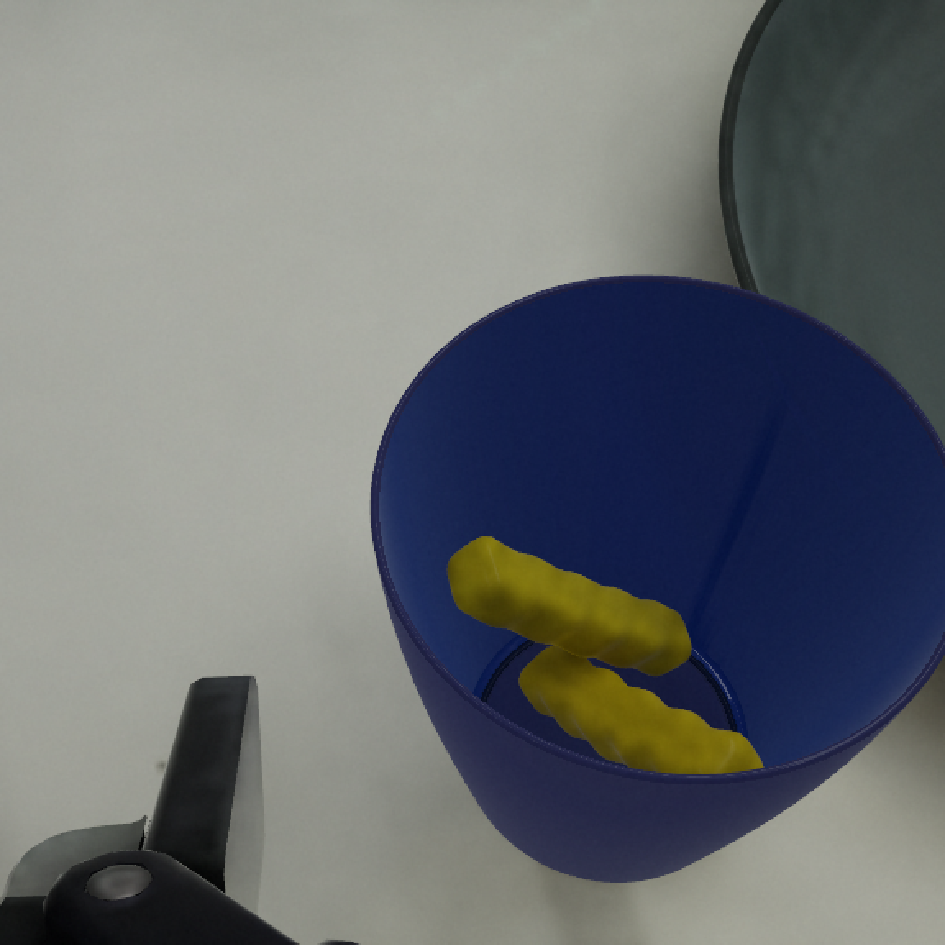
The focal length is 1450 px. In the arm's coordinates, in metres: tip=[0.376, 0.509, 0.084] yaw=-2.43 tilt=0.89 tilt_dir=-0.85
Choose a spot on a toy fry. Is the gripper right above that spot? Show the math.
Toy fry: pixel (650, 625)
Going straight down, the gripper lands at: (578, 855)
Offset right in the image: about 0.017 m
Offset up in the image: about 0.040 m
Image right, in the arm's axes = (cos(yaw), sin(yaw)) = (cos(-2.43), sin(-2.43)) = (-0.757, -0.653)
Image up, in the arm's axes = (-sin(yaw), cos(yaw)) = (0.653, -0.757)
Move = offset right * image right + offset up * image up = 0.017 * (-0.757, -0.653) + 0.040 * (0.653, -0.757) = (0.013, -0.041) m
Target = tip + move = (0.376, 0.509) + (0.013, -0.041) = (0.389, 0.468) m
Distance to move = sqrt(0.013^2 + (-0.041)^2) = 0.043 m
Lined up (within 0.02 m)? 0.043 >= 0.02, so no
